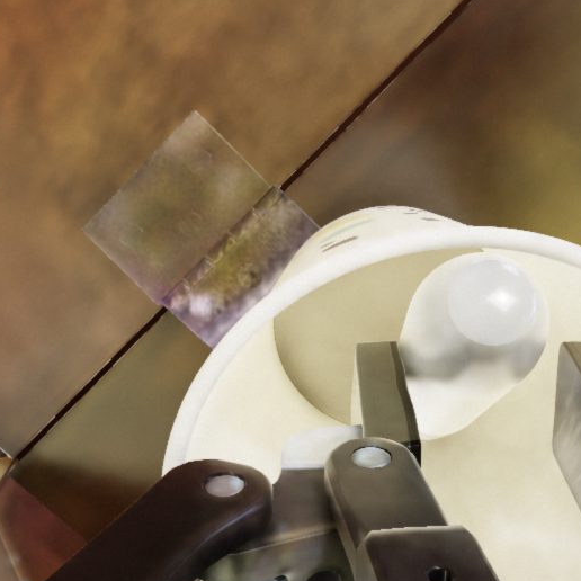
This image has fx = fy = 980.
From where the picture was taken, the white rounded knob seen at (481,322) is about 12 centimetres away.
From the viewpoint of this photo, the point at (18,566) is 24 centimetres away.
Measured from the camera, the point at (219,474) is 12 centimetres away.
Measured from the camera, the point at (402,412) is 14 centimetres away.
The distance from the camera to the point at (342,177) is 25 centimetres.
